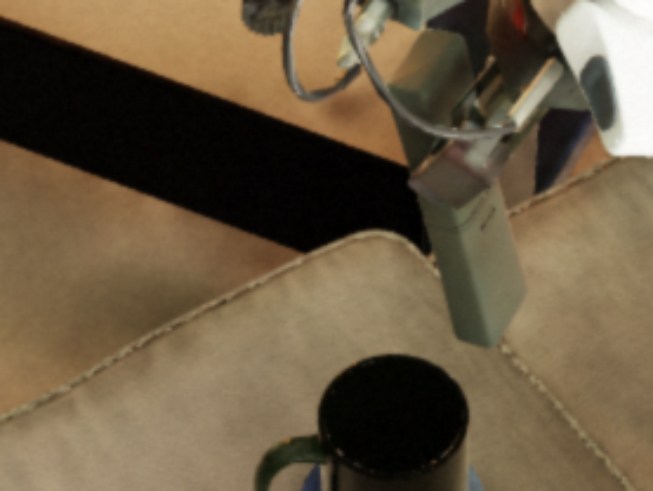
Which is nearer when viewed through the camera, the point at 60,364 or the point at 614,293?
the point at 614,293

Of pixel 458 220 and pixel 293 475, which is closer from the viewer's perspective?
pixel 458 220

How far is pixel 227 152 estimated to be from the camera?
2248mm

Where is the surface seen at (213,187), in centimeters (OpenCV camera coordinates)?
(-9.3, -4.7, 229.1)

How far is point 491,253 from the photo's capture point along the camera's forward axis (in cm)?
143.5

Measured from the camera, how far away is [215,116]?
2.22 metres

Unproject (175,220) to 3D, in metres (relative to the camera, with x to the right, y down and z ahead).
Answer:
(-0.126, -0.021, 2.338)

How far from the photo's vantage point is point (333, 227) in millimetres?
2252

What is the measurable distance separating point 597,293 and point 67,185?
0.73 meters

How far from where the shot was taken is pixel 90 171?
2357 mm

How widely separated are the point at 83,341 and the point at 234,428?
2.005 ft

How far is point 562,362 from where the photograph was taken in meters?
1.73

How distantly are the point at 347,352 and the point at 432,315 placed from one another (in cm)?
5.9

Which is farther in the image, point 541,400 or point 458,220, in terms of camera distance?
point 541,400

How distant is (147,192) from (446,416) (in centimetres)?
82.8

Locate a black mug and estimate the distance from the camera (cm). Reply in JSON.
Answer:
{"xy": [394, 414], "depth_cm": 157.7}

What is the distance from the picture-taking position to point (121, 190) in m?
2.36

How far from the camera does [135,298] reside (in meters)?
2.28
